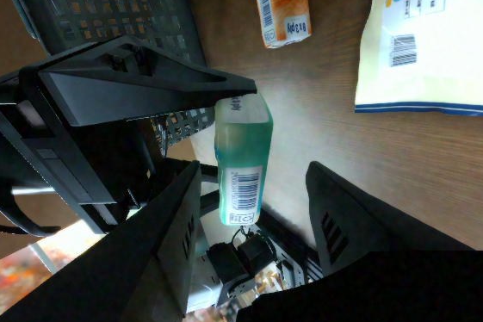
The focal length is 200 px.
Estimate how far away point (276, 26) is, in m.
0.192
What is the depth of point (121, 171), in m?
0.109
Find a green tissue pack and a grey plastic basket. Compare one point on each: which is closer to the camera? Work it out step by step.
Green tissue pack: pixel (254, 132), depth ≈ 7.8 cm
Grey plastic basket: pixel (51, 25), depth ≈ 29.5 cm
Depths: 7.8 < 29.5
Closer to the camera: green tissue pack
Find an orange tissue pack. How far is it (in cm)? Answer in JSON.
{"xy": [288, 26], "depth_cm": 19.7}
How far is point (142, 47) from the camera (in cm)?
10.5
